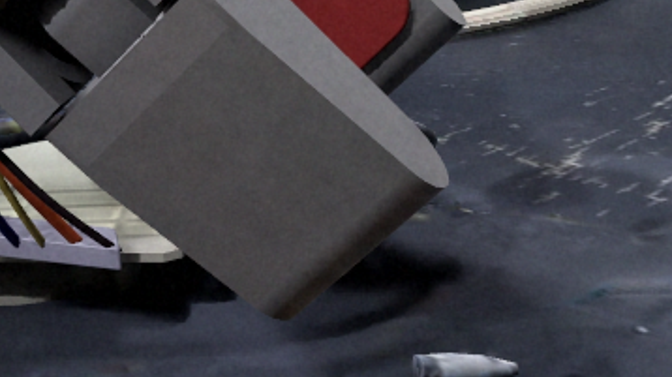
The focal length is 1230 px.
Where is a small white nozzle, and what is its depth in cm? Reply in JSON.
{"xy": [458, 366], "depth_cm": 25.1}
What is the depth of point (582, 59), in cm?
46.7
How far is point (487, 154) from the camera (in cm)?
37.9
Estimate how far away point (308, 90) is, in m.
0.176
